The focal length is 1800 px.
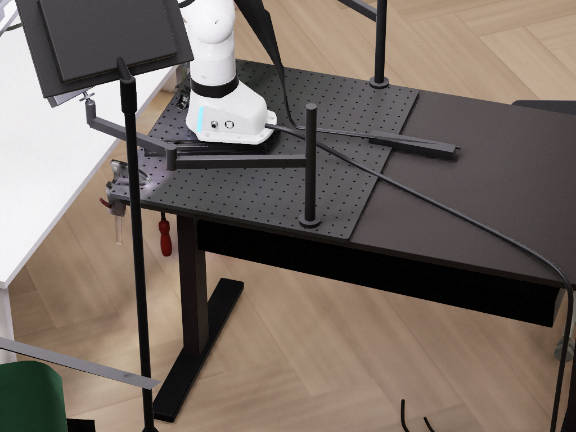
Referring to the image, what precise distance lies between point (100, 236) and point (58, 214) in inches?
43.73

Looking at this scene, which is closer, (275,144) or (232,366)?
(275,144)

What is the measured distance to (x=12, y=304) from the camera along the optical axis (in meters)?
5.19

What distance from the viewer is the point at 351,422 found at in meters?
4.79

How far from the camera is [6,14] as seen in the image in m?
4.11

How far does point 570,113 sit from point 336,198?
1055 millimetres

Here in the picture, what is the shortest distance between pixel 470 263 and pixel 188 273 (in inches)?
37.56

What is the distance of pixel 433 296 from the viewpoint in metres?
4.58

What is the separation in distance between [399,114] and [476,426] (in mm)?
867

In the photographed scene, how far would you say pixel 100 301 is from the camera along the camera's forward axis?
5.20 meters

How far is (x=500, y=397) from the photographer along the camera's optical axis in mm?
4866

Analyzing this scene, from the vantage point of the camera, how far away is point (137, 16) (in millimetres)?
3758

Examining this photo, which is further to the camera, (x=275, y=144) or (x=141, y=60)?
(x=275, y=144)

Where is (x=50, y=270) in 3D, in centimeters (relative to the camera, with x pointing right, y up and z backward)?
(-70.2, -16.2, -531.7)

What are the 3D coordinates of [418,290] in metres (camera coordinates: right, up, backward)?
(0.332, -0.190, -4.581)

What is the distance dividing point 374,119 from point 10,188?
92.9 centimetres

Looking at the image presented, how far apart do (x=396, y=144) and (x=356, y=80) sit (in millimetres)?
317

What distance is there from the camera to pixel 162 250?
14.598 ft

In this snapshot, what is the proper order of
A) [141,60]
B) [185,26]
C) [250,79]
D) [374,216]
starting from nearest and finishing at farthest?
[141,60] < [374,216] < [250,79] < [185,26]

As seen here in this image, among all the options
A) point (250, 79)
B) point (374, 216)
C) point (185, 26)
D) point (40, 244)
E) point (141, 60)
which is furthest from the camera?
point (40, 244)

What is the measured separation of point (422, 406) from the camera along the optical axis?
15.873 feet

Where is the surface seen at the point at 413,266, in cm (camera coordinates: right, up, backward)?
(31.7, -12.9, -455.9)

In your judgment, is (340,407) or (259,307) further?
(259,307)
